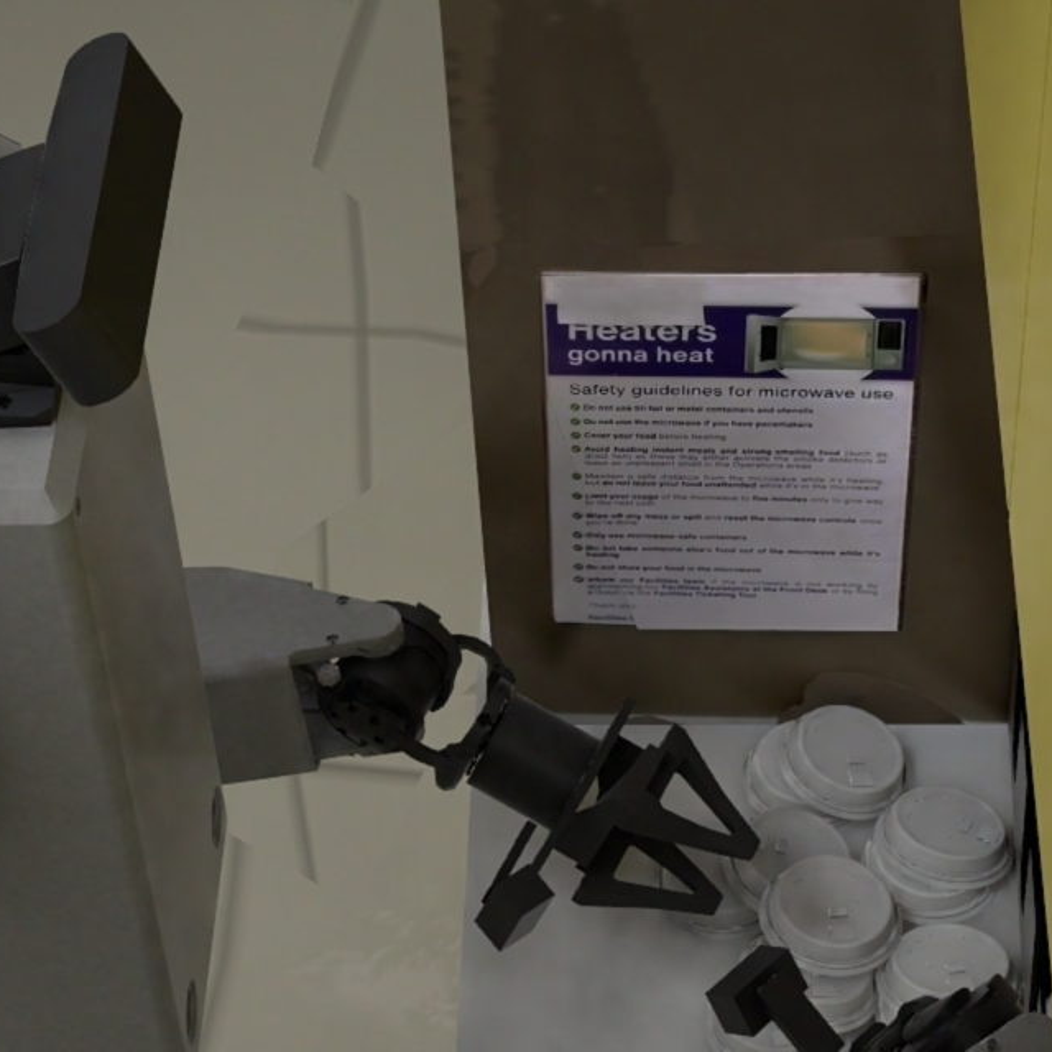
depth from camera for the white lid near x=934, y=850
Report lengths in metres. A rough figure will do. 2.0 m
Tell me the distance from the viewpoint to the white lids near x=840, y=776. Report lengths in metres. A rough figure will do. 2.0 m
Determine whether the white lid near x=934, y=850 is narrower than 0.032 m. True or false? false
